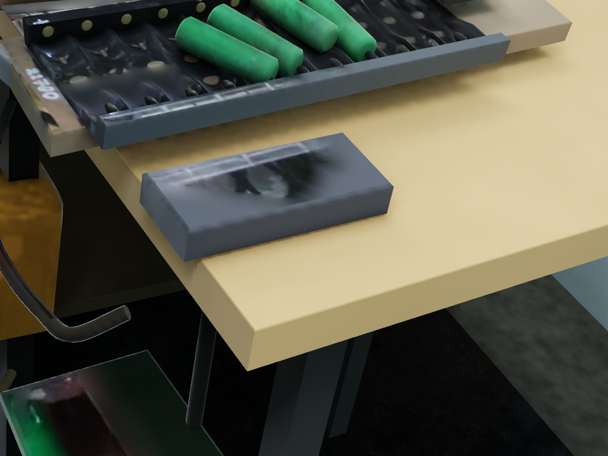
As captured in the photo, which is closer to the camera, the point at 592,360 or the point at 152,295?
the point at 152,295

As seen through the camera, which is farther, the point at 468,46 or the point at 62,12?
the point at 468,46

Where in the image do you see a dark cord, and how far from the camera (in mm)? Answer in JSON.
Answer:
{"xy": [40, 306], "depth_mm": 621}

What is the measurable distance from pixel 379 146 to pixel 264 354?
18.7 cm

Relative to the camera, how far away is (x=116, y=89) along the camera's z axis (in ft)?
2.102

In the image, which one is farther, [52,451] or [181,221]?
[52,451]

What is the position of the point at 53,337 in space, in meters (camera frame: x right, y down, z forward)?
(-0.345, 0.150, 1.563)

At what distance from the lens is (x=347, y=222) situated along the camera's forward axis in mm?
633

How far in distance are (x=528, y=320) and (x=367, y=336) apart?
45.0 cm

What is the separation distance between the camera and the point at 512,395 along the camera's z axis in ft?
5.320

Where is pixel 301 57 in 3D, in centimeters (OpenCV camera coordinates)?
(-0.2, -10.2, 67.7)

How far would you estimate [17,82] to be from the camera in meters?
0.636

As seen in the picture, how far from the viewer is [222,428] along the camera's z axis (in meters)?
1.483

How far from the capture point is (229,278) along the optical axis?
0.581 metres

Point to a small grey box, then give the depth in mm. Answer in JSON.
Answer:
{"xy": [342, 187], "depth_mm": 623}

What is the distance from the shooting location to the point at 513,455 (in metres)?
1.530

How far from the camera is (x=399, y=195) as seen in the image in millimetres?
666

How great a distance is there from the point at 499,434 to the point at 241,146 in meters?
0.987

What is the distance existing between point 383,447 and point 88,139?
0.971 meters
